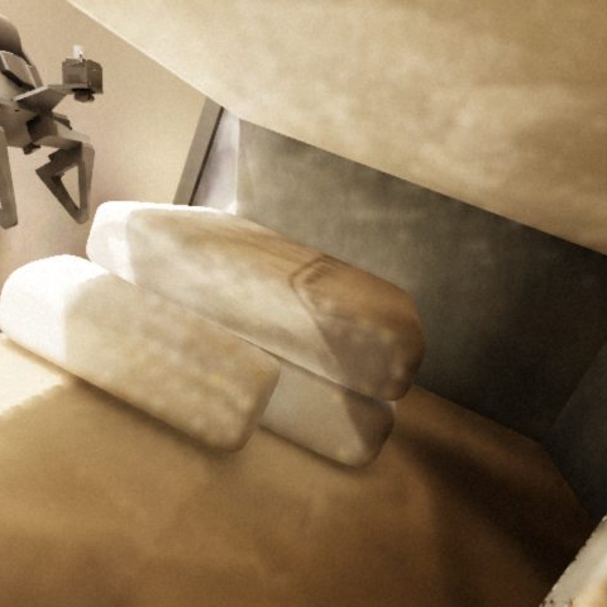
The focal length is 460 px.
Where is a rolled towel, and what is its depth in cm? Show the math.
Location: (202, 372)
Edges: (7, 280), (264, 412)
Apparent size = sqrt((264 - 7)^2 + (412 - 280)^2) = 289 px
Physical size: about 21.6 cm
Depth = focal length * physical size / apparent size = 460 * 21.6 / 289 = 34.4 cm
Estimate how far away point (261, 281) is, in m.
0.383
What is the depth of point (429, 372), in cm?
64.7
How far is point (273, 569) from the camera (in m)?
0.257
